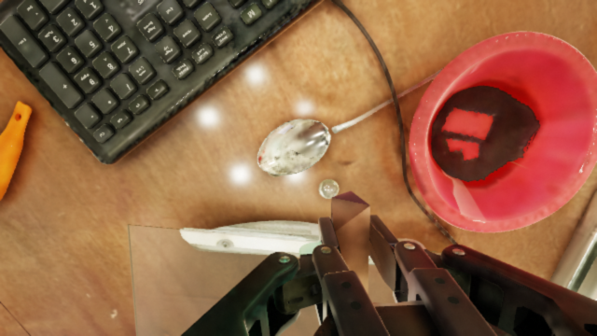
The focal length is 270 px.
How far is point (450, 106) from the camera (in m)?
0.235
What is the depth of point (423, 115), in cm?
19.1
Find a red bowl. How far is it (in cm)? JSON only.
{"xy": [498, 146], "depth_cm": 24.4}
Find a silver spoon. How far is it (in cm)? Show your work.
Pixel: (291, 142)
Edges: (268, 172), (318, 122)
Size in pixels = √((318 − 268)² + (172 − 122)²) = 71 px
True size ≈ 6.1 cm
Distance = focal length × true size ÷ size in pixels = 270 × 6.1 ÷ 71 = 23.2 cm
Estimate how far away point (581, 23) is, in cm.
22.8
